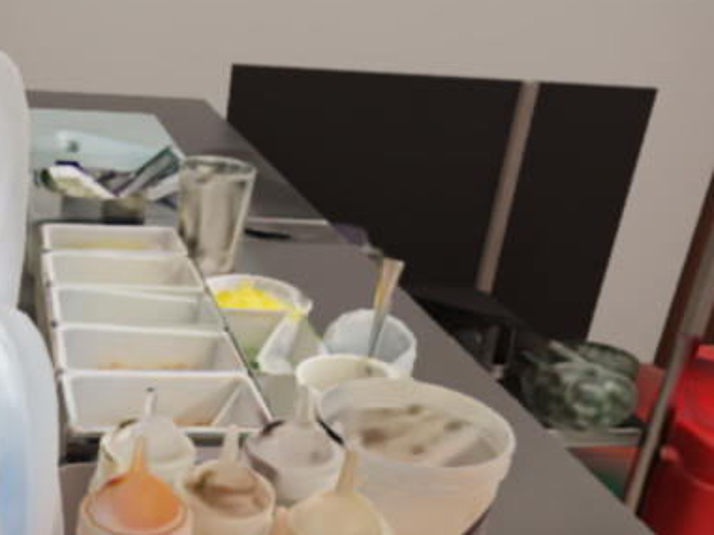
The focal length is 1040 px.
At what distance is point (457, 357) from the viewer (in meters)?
1.092

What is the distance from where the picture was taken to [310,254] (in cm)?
135.2

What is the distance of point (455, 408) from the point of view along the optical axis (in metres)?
0.737

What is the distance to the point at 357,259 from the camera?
1.357 m

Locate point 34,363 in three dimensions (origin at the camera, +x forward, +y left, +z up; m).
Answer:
(0.405, 0.130, -0.038)

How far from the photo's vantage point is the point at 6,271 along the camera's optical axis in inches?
16.45

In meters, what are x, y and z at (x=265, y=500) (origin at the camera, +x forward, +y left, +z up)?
(0.482, 0.042, -0.109)

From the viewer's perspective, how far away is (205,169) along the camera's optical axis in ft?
3.667

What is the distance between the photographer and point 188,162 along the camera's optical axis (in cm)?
110.0

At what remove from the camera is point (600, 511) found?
835 mm
